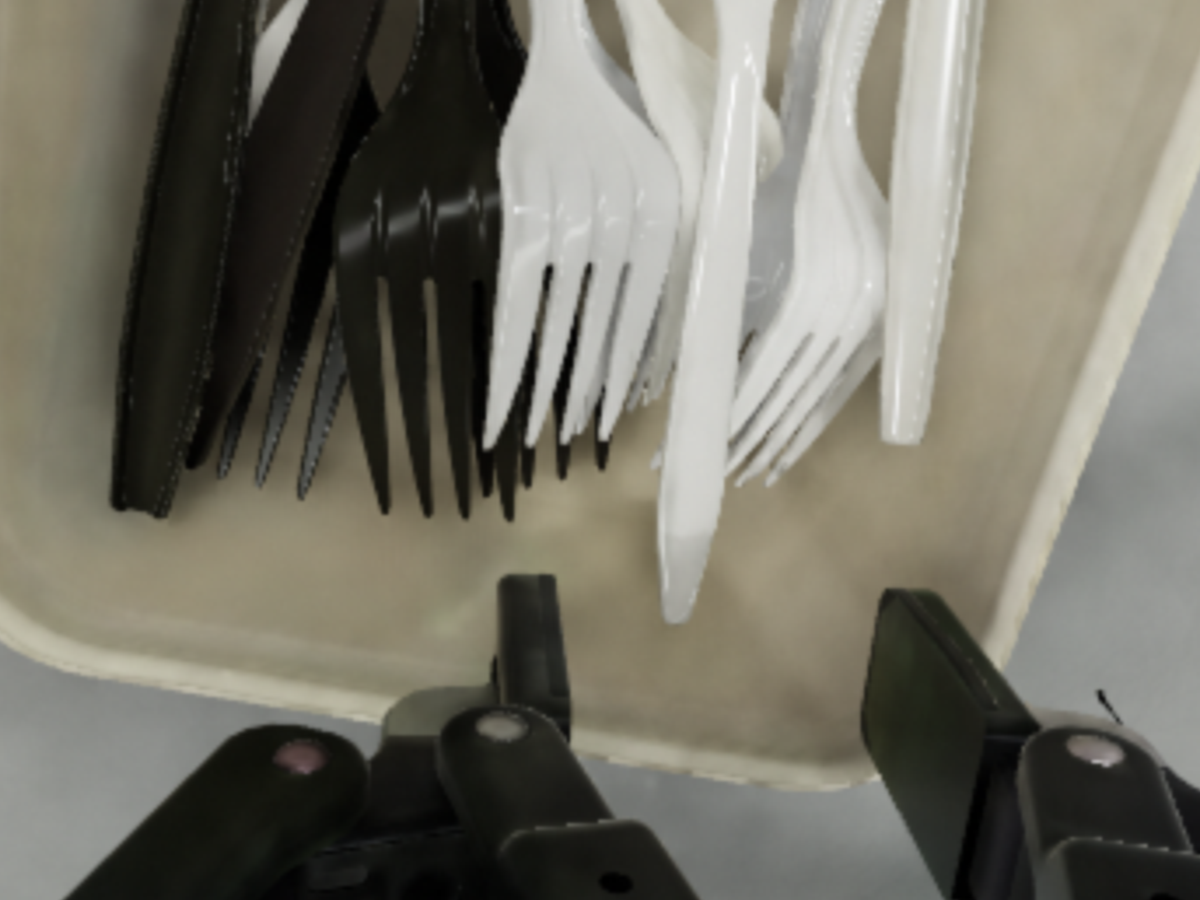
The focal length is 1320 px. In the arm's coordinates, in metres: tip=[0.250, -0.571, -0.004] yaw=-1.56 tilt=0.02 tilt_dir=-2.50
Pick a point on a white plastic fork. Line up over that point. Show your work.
White plastic fork: at (582, 187)
Where the gripper would land: (676, 556)
Error right in the image ≈ -0.018 m
Error up in the image ≈ 0.053 m
Image right, in the arm's axes = (cos(yaw), sin(yaw)) = (cos(-1.56), sin(-1.56)) = (0.011, -1.000)
Image up, in the arm's axes = (-sin(yaw), cos(yaw)) = (1.000, 0.011)
Move = error right * image right + error up * image up = -0.018 * (0.011, -1.000) + 0.053 * (1.000, 0.011) = (0.053, 0.019) m
New position = tip + move = (0.250, -0.571) + (0.053, 0.019) = (0.303, -0.552) m
Length of the move = sqrt(0.053^2 + 0.019^2) = 0.056 m
Already lined up (within 0.02 m)? 0.056 >= 0.02, so no
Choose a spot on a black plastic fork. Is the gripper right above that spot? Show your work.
Black plastic fork: at (397, 225)
Where the gripper would land: (676, 556)
Error right in the image ≈ -0.043 m
Error up in the image ≈ 0.046 m
Image right, in the arm's axes = (cos(yaw), sin(yaw)) = (cos(-1.56), sin(-1.56)) = (0.011, -1.000)
Image up, in the arm's axes = (-sin(yaw), cos(yaw)) = (1.000, 0.011)
Move = error right * image right + error up * image up = -0.043 * (0.011, -1.000) + 0.046 * (1.000, 0.011) = (0.046, 0.044) m
New position = tip + move = (0.250, -0.571) + (0.046, 0.044) = (0.296, -0.527) m
Length of the move = sqrt(0.046^2 + 0.044^2) = 0.064 m
Lined up (within 0.02 m)? 0.064 >= 0.02, so no
